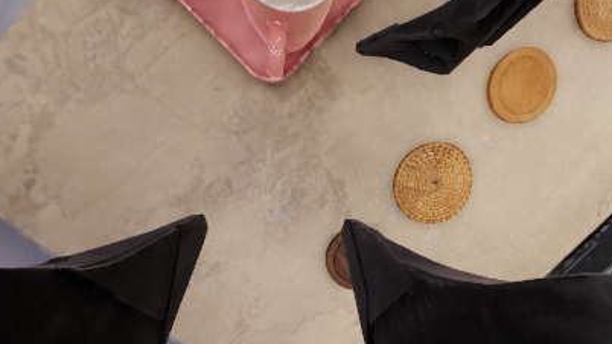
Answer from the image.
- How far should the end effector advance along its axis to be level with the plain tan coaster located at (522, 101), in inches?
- 7.8 in
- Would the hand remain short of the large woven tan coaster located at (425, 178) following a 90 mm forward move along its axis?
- yes
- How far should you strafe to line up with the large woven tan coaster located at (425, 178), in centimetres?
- right: 17.6 cm
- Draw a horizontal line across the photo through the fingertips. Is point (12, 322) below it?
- yes
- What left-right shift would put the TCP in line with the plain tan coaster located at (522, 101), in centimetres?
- right: 29.8 cm
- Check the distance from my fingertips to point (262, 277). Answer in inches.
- 8.1 in
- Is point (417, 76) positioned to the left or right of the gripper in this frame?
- right
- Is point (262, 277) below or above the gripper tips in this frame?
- below
